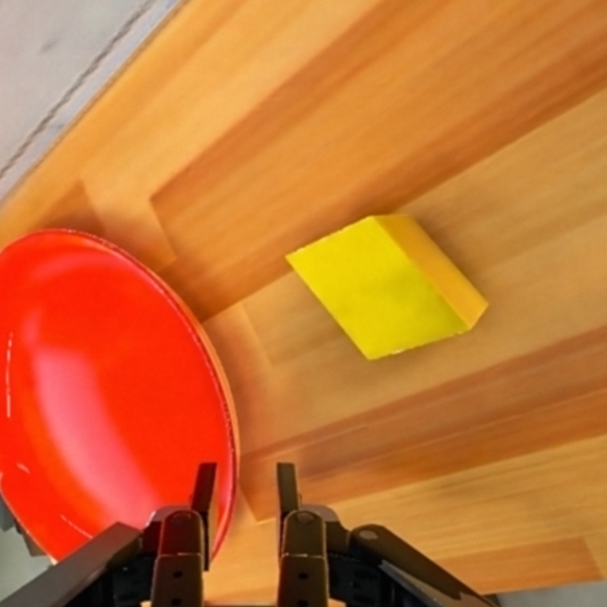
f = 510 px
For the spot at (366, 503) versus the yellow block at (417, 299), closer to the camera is the yellow block at (417, 299).
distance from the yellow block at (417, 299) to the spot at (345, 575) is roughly 8 cm
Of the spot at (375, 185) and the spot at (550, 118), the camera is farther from the spot at (375, 185).
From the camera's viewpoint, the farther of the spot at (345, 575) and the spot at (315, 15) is the spot at (315, 15).
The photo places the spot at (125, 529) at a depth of 14 cm.
